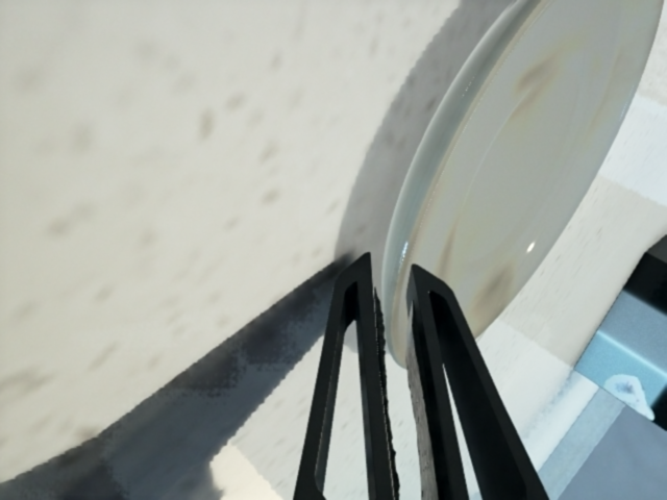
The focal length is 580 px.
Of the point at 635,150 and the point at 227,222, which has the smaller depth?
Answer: the point at 227,222
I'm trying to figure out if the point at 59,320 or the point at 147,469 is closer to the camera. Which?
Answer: the point at 59,320
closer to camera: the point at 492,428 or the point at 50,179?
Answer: the point at 50,179
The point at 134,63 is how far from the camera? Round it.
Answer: 7 centimetres
